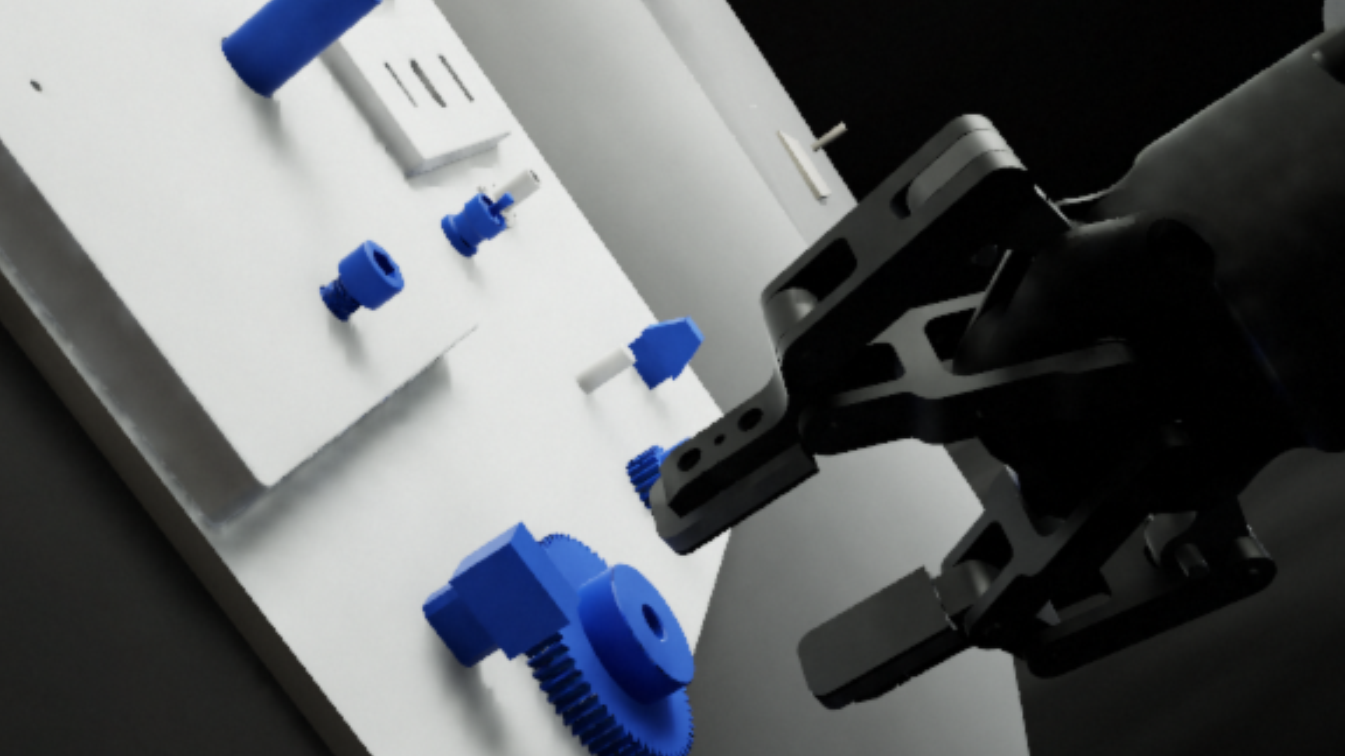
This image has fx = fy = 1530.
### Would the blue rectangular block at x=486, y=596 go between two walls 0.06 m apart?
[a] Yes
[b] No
a

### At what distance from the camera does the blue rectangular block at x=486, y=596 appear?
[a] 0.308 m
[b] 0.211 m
a

